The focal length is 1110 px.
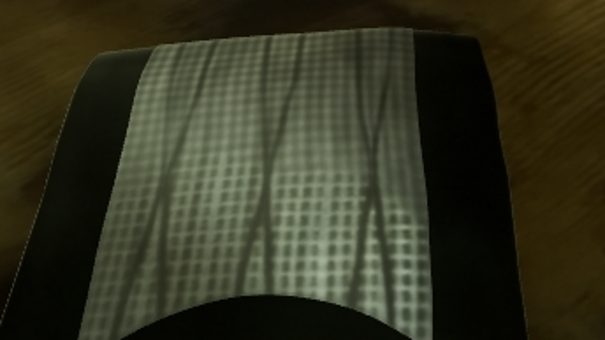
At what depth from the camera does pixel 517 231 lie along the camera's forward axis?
22.7 centimetres

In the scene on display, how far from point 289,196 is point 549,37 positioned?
112 millimetres

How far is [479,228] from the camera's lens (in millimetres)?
189

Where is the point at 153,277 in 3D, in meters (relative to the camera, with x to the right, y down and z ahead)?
(-0.025, 0.018, 0.189)

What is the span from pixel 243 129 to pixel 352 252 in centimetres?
3.9

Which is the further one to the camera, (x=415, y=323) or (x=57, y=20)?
(x=57, y=20)

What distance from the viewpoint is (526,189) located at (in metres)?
0.237

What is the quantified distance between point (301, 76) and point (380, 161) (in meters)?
0.032

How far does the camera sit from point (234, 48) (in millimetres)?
238

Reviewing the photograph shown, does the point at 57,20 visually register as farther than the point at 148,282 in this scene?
Yes

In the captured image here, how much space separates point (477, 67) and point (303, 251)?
0.063m

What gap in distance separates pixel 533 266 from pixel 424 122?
38mm

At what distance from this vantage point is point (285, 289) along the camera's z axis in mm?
183

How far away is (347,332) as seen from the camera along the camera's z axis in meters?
0.176

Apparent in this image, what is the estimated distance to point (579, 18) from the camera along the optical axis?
286 mm

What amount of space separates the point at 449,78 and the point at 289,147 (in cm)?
3.8

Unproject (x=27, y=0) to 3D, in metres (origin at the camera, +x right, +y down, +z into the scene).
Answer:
(-0.073, -0.045, 0.302)

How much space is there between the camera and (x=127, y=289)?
188 mm

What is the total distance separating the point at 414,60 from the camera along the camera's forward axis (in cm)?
22.5

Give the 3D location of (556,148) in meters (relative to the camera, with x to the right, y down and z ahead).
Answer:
(0.057, -0.005, 0.247)
